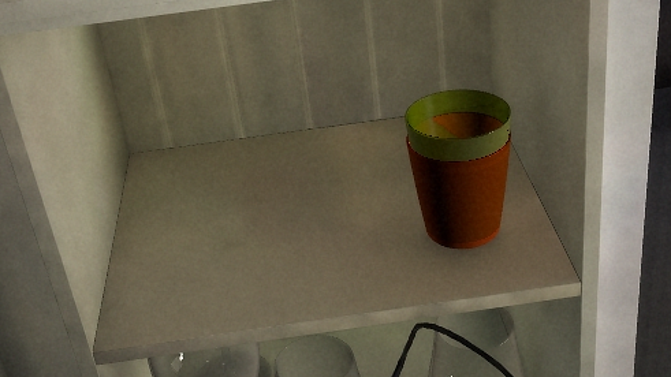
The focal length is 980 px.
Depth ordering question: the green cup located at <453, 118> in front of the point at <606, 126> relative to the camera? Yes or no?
yes
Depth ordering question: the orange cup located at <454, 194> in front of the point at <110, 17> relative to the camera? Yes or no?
no
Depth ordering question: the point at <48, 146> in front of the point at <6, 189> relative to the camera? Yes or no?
yes
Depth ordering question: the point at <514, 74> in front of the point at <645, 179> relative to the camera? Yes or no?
yes
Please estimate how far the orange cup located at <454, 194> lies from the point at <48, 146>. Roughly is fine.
Close to 28 centimeters.
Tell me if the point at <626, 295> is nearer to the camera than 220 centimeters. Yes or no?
yes
